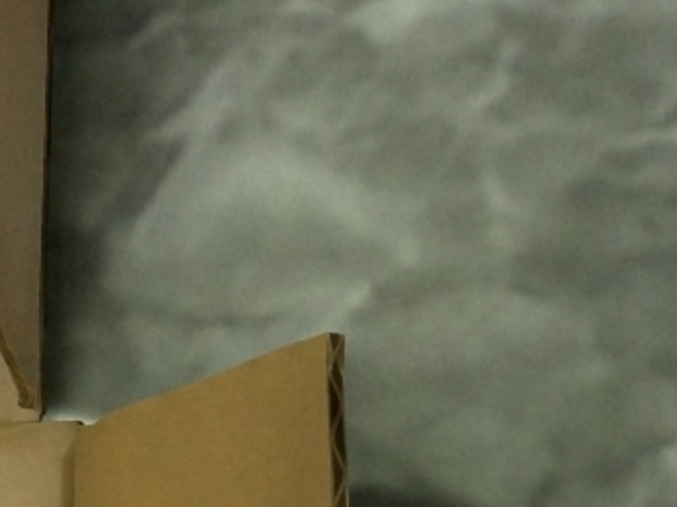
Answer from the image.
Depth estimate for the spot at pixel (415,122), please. 139 mm
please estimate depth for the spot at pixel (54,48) 143 mm
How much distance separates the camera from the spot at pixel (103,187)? 139 mm
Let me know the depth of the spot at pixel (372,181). 138 mm
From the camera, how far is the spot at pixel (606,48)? 140 mm
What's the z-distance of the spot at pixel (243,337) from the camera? 135 mm
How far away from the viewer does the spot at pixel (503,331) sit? 133 mm
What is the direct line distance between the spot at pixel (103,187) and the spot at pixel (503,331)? 36 mm
